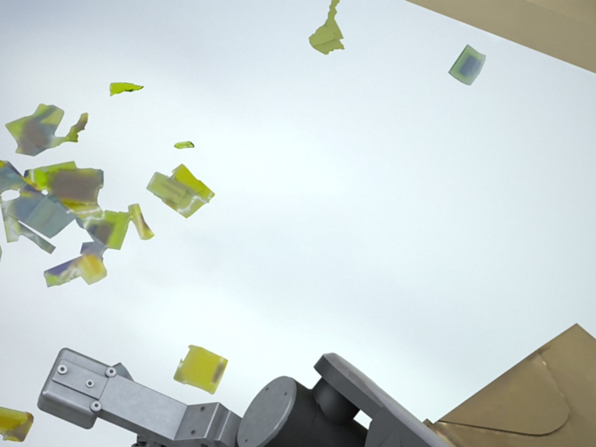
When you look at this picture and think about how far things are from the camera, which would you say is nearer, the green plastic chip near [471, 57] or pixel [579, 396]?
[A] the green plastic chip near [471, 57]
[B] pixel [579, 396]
B
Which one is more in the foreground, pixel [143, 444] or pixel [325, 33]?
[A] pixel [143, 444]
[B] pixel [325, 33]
A
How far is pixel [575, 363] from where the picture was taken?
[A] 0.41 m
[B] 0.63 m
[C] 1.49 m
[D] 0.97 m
C
